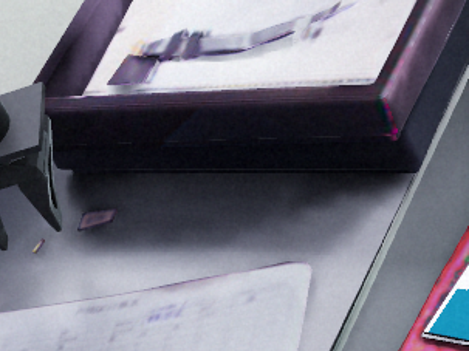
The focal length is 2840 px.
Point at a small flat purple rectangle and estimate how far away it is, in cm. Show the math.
Location: (95, 220)
Endpoints: (79, 223), (117, 212)
Apparent span = sqrt((117 - 79)^2 + (223 - 212)^2) = 40 px
Actual span: about 2.9 cm
Distance from the camera = focal length * actual span / apparent span = 2840 * 2.9 / 40 = 205.9 cm
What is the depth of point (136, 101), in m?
1.966
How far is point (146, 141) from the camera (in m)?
1.981
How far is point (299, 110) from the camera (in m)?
1.900
